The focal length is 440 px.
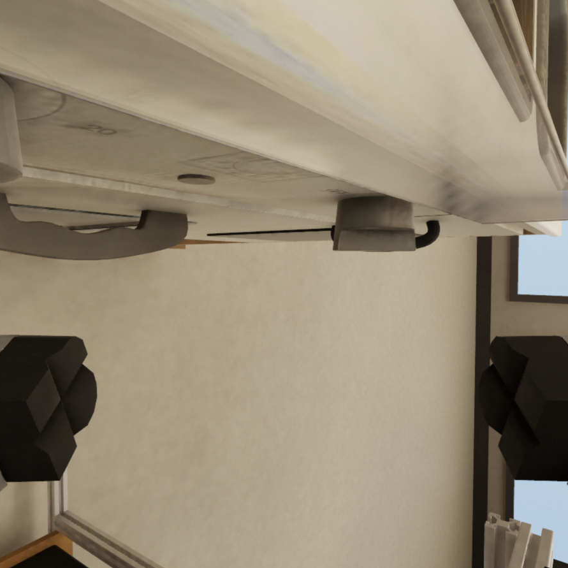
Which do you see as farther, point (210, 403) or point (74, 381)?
point (210, 403)

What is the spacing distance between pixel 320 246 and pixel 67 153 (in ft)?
4.16

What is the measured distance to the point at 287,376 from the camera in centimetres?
125.1

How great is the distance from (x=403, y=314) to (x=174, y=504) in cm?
135.9

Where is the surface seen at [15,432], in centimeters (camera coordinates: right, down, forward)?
(-3.9, 2.2, 6.5)

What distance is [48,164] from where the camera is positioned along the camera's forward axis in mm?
138

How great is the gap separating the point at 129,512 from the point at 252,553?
1.499 ft

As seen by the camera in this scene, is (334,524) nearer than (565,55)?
No

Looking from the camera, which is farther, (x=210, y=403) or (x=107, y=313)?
(x=210, y=403)

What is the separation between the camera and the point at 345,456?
5.120ft

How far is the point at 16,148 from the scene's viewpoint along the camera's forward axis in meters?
0.08

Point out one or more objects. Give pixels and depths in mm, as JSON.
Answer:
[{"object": "gray stove knob", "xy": [363, 220], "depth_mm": 202}]

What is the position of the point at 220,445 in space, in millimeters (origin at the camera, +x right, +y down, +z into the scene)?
(-147, 378, 1038)

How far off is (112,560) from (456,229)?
0.58m

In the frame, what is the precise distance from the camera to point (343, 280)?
4.966ft

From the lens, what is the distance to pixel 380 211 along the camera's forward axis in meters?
0.20

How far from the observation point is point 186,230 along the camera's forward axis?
26.2 cm

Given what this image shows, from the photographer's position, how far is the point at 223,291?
1028 mm
